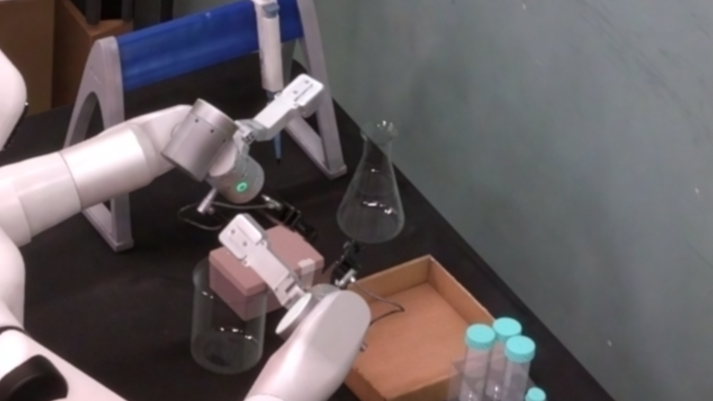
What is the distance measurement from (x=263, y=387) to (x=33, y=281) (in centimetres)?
61.2

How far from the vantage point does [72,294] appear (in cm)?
462.1

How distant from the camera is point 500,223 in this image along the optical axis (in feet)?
17.246

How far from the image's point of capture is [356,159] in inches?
192.01

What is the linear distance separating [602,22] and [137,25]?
145.1 centimetres

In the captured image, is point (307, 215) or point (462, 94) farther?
point (462, 94)

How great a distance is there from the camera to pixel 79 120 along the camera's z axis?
4.695 metres

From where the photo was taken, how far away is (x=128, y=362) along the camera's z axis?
452.9cm

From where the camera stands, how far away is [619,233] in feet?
16.331

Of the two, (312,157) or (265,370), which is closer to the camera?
(265,370)

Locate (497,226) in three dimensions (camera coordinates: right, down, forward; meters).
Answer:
(0.197, 0.036, 5.268)

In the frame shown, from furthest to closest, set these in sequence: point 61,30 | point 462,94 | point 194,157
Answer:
point 61,30, point 462,94, point 194,157

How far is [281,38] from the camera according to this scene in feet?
15.471

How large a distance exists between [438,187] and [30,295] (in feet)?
3.084

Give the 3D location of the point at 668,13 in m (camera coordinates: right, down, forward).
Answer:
(0.390, -0.235, 4.713)

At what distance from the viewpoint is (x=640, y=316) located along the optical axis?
4995 mm

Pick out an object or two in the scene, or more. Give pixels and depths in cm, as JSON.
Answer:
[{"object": "large clear glass beaker", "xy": [224, 301], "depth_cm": 444.8}, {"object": "clear conical flask", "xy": [368, 220], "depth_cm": 472.0}, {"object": "blue pipette stand", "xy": [157, 51], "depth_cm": 461.9}]

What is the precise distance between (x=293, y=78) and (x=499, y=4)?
305 millimetres
